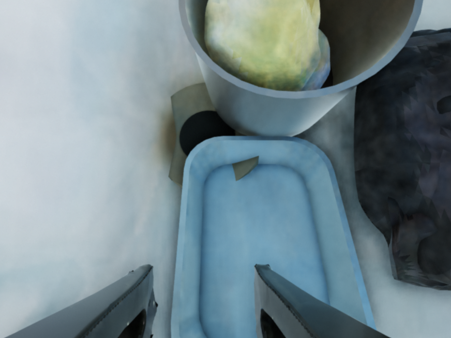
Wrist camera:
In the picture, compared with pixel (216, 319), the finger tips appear higher.
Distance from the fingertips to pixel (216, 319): 4.0 cm.
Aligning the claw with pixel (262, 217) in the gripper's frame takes 3.1 cm right and 0.0 cm up.
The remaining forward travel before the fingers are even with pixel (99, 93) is 6.2 cm.
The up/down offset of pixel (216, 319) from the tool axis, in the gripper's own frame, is 3.4 cm down.
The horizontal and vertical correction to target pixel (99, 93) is 5.6 cm left and 6.7 cm up.
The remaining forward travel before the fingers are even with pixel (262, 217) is 5.1 cm.
